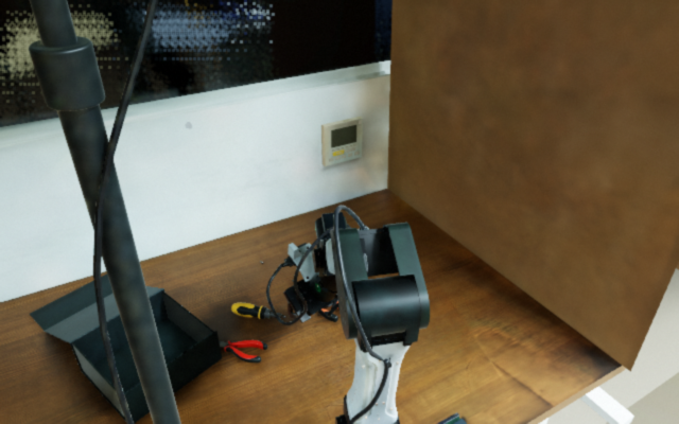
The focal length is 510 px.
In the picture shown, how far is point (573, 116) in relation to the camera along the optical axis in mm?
925

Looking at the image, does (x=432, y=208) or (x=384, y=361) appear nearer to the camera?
(x=384, y=361)

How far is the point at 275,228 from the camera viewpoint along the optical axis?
4.598 feet

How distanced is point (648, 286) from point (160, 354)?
0.84 m

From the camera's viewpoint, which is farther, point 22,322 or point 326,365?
point 22,322

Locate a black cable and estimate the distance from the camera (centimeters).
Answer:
(118, 123), 31.3 centimeters

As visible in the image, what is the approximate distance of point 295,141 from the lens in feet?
4.39

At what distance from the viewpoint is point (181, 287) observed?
1.19m

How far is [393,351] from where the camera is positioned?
58.2cm

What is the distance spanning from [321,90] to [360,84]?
0.377ft

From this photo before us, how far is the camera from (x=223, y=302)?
115.2cm

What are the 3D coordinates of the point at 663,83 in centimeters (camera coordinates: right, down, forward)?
(49.2, -19.6, 77.0)

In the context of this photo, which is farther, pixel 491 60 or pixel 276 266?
pixel 276 266

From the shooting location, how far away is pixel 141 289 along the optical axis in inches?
15.25

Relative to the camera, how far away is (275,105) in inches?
49.56

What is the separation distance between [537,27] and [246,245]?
0.85 metres

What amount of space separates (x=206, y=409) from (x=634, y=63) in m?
0.93

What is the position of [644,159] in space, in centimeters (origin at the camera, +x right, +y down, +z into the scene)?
(50.1, -8.6, 83.3)

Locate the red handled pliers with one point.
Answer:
(260, 345)
